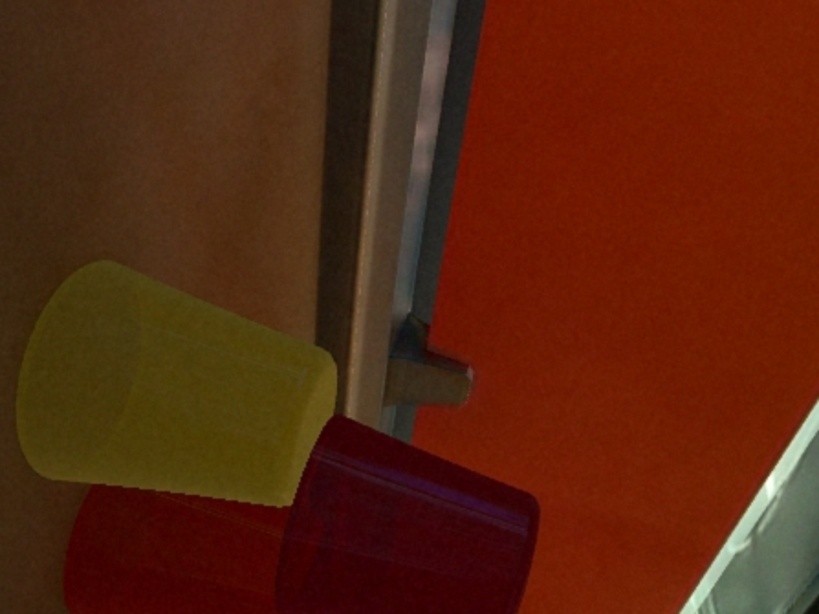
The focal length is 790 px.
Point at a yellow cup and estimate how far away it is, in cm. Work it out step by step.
Location: (220, 396)
Endpoints: (135, 487), (211, 304)
Span in the image = sqrt((211 - 135)^2 + (487 - 304)^2) = 198 px
Real span: about 6.3 cm
Depth = focal length * real span / span in the image = 790 * 6.3 / 198 = 25.1 cm
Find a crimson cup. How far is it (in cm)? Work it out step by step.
Location: (374, 488)
Endpoints: (289, 509), (530, 569)
Span in the image = sqrt((530 - 289)^2 + (569 - 509)^2) = 248 px
Real span: about 8.1 cm
Depth = focal length * real span / span in the image = 790 * 8.1 / 248 = 25.8 cm
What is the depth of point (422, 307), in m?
1.024
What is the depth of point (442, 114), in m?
0.771
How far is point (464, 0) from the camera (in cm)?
72.5
